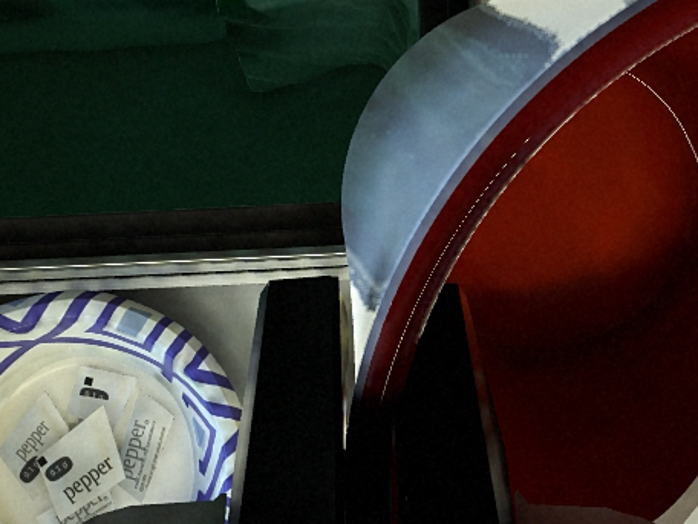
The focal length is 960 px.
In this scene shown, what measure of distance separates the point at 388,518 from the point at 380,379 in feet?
0.040

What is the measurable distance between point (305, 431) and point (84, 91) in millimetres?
382

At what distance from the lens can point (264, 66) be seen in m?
0.378

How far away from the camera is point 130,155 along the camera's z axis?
0.420 metres

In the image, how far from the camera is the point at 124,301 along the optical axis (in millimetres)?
390

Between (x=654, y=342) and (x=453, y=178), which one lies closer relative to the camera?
(x=453, y=178)

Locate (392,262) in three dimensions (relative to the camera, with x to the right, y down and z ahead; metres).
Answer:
(0.004, 0.000, 0.080)

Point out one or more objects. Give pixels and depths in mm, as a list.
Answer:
- pepper packet (71, 471): 415 mm
- blue patterned dish (29, 343): 404 mm

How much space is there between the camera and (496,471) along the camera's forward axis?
6.7 cm

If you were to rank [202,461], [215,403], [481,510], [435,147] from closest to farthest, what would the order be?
[481,510], [435,147], [215,403], [202,461]

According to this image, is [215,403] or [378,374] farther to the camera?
[215,403]

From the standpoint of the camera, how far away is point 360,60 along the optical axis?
0.409 meters

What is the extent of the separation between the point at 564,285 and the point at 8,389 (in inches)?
12.18

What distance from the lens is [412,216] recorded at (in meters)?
0.081

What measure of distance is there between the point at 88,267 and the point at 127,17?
0.649ft

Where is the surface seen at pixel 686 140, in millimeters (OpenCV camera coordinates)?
(61, -22, 174)

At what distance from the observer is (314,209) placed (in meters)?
0.215

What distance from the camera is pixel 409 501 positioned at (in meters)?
0.063
